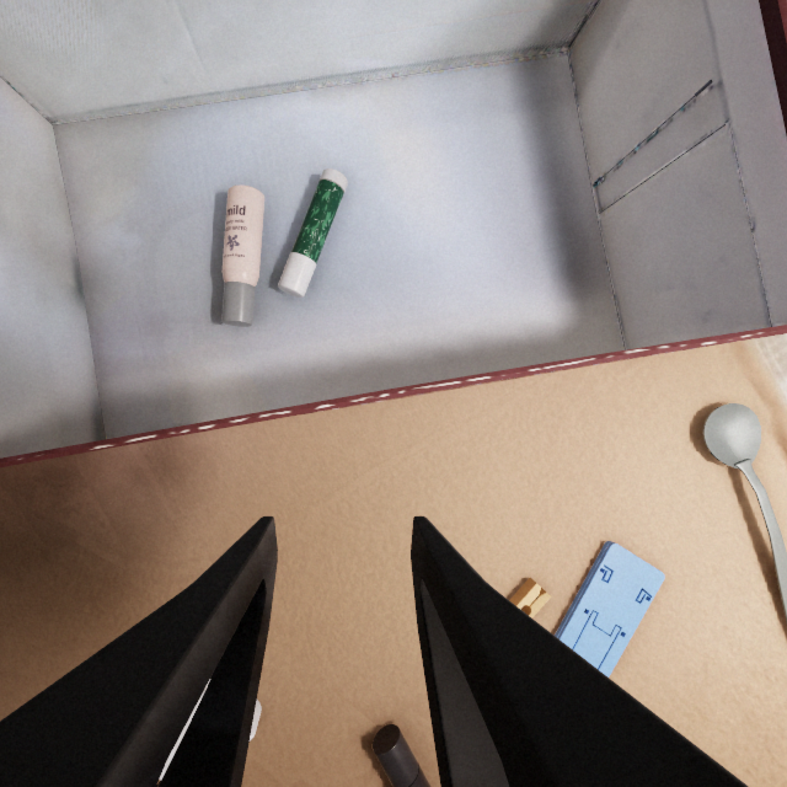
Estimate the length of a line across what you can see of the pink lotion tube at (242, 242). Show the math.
True size ≈ 5.0 cm
Opposite edges: (240, 281), (247, 185)
Size in the image = sqrt((247 - 240)^2 + (281 - 185)^2) = 96 px
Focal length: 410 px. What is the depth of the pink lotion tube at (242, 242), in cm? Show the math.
Distance = focal length * true size / size in the image = 410 * 5.0 / 96 = 21.4 cm
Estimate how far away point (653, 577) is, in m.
0.234
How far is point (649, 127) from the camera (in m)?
0.196
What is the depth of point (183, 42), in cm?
19.6
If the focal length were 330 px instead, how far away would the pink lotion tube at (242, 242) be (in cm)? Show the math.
Distance = focal length * true size / size in the image = 330 * 5.0 / 96 = 17.2 cm
